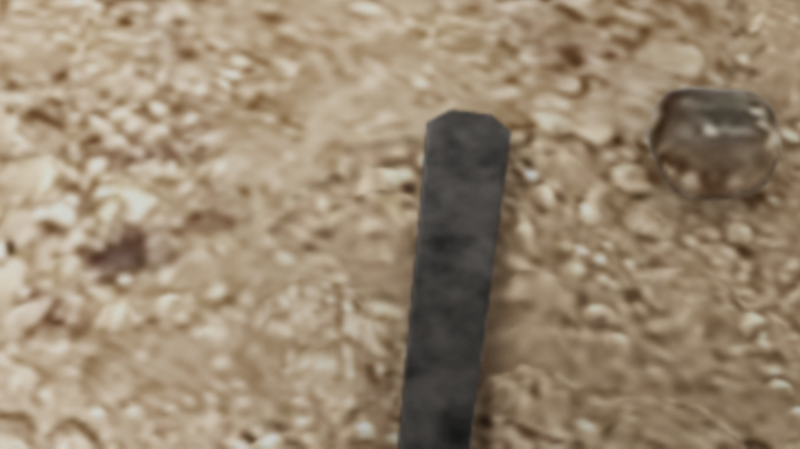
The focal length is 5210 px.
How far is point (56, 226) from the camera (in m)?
0.719
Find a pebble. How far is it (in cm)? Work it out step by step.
Position in the image: (702, 130)
Edges: (650, 144), (779, 144)
Span in pixels = 779 - 650 = 129 px
True span ~ 1.8 cm
Distance = focal length * true span / span in pixels = 5210 * 1.8 / 129 = 72.7 cm
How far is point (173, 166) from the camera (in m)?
0.728
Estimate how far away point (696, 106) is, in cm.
73.0
